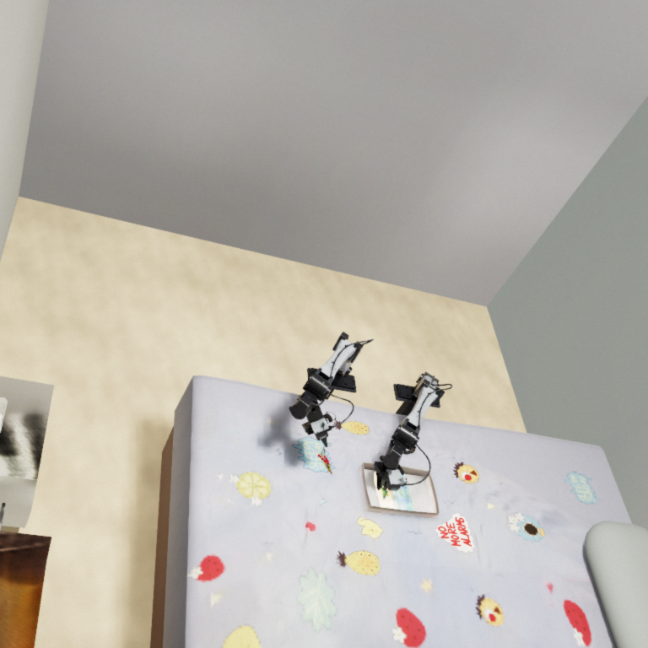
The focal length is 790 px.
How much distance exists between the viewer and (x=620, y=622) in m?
2.822

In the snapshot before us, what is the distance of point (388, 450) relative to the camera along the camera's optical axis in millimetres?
2819

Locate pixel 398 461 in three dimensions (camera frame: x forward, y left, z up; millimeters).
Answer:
(2789, -265, -486)

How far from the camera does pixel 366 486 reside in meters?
2.940

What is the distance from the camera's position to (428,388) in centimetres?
295.5

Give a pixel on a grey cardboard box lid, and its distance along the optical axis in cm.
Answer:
[423,491], 303.2 cm

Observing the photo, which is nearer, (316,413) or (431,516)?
(316,413)

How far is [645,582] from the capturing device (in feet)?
9.588

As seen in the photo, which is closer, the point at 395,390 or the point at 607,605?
the point at 607,605

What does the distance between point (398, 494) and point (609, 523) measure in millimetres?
869

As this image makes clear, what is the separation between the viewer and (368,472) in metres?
2.990

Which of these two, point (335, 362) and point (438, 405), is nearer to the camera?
point (335, 362)

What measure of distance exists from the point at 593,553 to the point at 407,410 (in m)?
0.937

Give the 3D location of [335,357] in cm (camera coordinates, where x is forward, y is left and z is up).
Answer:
(277.5, -4.0, -11.8)

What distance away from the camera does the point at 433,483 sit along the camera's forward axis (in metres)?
3.033

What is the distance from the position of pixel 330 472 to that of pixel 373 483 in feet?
0.581

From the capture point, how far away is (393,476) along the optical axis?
2.855 meters

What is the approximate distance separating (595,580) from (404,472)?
0.817 meters
